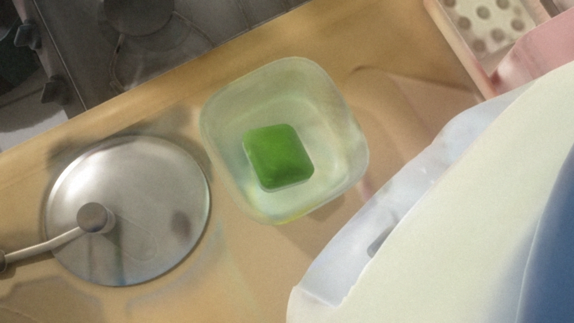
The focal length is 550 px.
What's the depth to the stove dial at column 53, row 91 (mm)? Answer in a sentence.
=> The stove dial at column 53, row 91 appears at a camera distance of 685 millimetres.
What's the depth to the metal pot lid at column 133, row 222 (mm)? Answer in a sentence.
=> The metal pot lid at column 133, row 222 appears at a camera distance of 567 millimetres.
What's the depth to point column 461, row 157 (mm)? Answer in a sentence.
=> Point column 461, row 157 appears at a camera distance of 304 millimetres.
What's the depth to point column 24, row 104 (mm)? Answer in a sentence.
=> Point column 24, row 104 appears at a camera distance of 1517 millimetres.
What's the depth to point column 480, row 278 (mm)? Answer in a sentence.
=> Point column 480, row 278 appears at a camera distance of 192 millimetres.
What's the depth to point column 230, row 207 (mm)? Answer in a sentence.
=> Point column 230, row 207 appears at a camera distance of 590 millimetres.
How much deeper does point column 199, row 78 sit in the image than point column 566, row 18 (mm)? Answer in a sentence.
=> The camera's distance to point column 199, row 78 is greater than its distance to point column 566, row 18 by 112 millimetres.
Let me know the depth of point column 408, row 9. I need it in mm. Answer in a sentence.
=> Point column 408, row 9 lies at roughly 650 millimetres from the camera.
